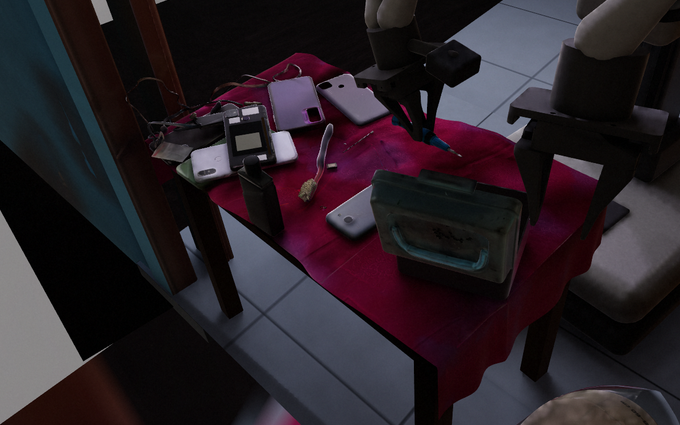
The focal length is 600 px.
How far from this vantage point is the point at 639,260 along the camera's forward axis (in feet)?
3.495

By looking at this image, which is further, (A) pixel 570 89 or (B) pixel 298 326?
(B) pixel 298 326

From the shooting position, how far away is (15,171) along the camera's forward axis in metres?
1.843

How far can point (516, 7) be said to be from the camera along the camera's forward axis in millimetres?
2235

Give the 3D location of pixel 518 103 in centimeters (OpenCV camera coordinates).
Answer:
(13.1, -8.0, 44.5)

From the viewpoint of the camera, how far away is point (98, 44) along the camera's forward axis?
97.5 centimetres

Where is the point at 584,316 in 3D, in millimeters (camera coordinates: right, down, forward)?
(445, 189, 1107)

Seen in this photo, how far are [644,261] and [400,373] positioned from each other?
1.585ft

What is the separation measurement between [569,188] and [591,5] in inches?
13.52

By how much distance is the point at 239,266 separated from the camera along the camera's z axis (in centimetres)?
140.8

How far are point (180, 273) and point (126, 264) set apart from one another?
0.806 ft

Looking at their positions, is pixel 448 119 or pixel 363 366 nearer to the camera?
pixel 363 366

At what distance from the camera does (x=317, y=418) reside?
1.111 m

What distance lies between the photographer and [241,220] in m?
0.894

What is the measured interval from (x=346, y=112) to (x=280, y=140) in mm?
131

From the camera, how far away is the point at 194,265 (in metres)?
1.424

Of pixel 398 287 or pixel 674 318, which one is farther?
pixel 674 318
